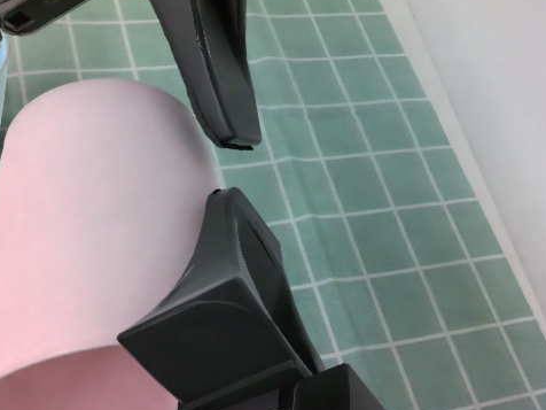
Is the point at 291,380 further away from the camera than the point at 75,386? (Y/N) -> N.
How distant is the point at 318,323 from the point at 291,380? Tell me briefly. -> Roughly 356 mm.
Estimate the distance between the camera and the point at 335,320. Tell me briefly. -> 482 mm or so.
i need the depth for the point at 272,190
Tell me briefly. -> The camera is 525 mm from the point at 272,190.
